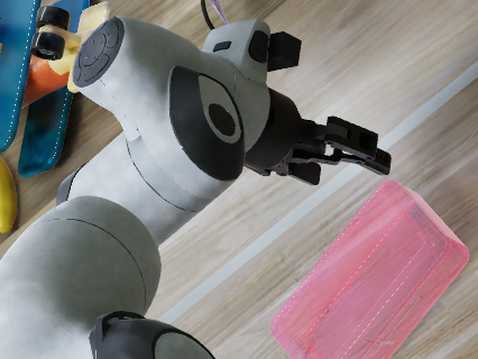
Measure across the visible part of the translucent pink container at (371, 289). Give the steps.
Physical span ≈ 12.3 cm
Endpoints: (324, 252), (416, 325)
Span in the image = sqrt((416 - 324)^2 + (325 - 252)^2) = 117 px
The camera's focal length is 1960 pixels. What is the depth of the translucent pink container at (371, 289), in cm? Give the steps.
Depth = focal length * physical span / span in the image = 1960 * 12.3 / 117 = 206.1 cm
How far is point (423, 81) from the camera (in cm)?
205.0
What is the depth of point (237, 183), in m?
2.19
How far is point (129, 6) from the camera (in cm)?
249.7
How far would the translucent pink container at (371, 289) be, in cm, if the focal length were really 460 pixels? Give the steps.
Depth = focal length * physical span / span in the image = 460 * 12.3 / 117 = 48.4 cm
